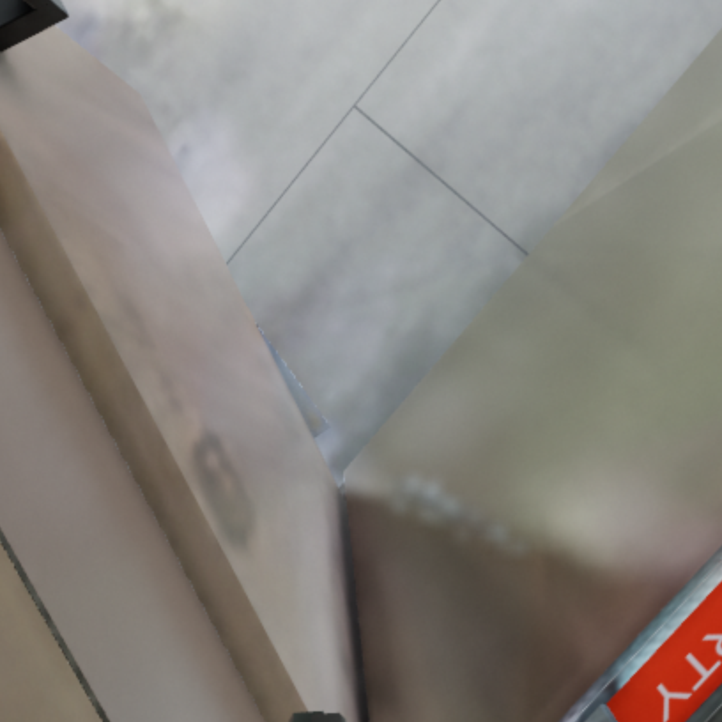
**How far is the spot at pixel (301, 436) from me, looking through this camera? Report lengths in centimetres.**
76.9 cm

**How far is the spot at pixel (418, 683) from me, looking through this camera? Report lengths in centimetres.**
41.7 cm

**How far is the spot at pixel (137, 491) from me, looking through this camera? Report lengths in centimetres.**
32.5 cm

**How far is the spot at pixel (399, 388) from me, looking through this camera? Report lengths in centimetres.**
96.1 cm

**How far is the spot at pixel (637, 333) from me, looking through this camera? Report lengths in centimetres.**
49.0 cm

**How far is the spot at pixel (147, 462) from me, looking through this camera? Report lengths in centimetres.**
33.3 cm

